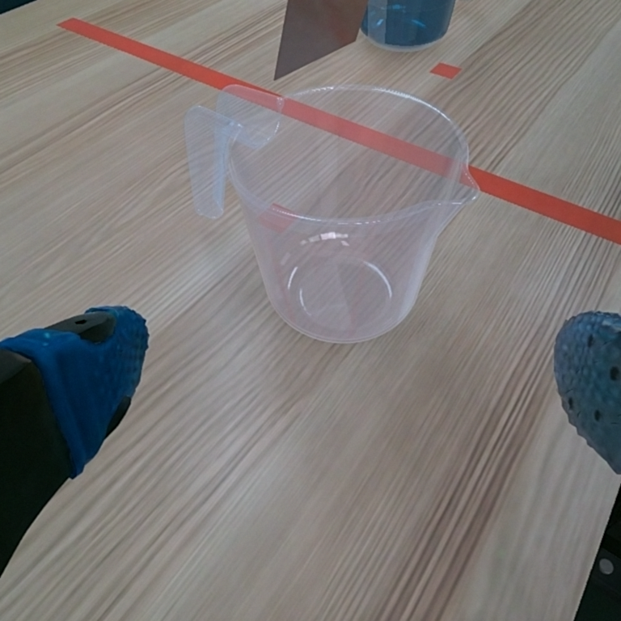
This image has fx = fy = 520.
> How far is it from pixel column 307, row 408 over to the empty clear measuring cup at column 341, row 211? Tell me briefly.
My estimate is 11 centimeters.
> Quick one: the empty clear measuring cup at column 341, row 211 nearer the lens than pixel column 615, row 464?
no
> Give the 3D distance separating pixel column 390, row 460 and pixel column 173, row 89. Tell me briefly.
33 centimeters
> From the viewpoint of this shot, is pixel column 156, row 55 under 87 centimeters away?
yes
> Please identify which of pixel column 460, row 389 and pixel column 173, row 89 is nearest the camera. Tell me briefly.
Pixel column 460, row 389 is closer.
